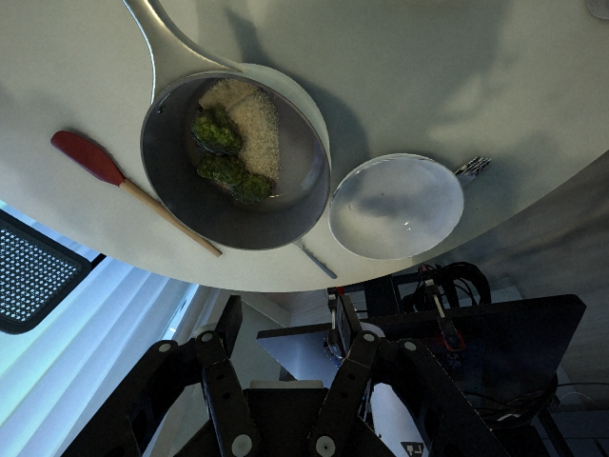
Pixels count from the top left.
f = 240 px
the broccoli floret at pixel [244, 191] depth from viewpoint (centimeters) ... 34.0
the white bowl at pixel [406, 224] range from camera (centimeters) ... 40.0
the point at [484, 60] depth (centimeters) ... 27.0
